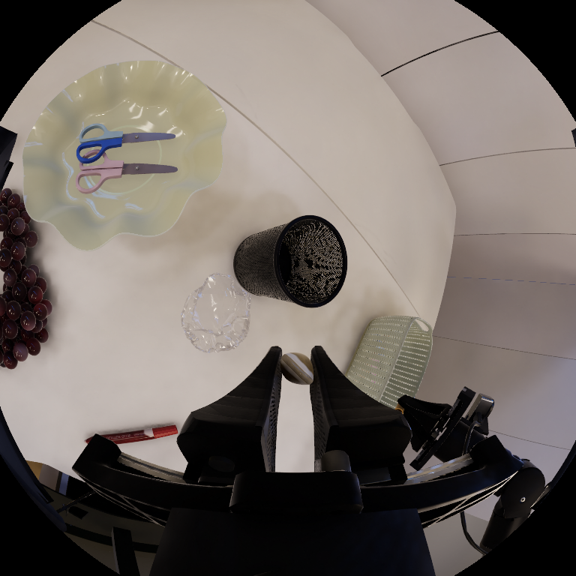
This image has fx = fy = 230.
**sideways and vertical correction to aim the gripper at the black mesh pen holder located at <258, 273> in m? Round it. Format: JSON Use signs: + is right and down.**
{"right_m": -0.04, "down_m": -0.02}

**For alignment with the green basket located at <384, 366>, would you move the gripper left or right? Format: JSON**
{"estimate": "right"}

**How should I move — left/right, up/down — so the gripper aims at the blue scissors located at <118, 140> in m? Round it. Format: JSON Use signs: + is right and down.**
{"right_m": -0.19, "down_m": -0.18}

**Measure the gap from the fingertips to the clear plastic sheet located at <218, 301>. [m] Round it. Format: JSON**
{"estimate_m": 0.14}

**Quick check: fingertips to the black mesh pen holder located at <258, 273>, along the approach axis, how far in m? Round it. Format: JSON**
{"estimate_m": 0.10}

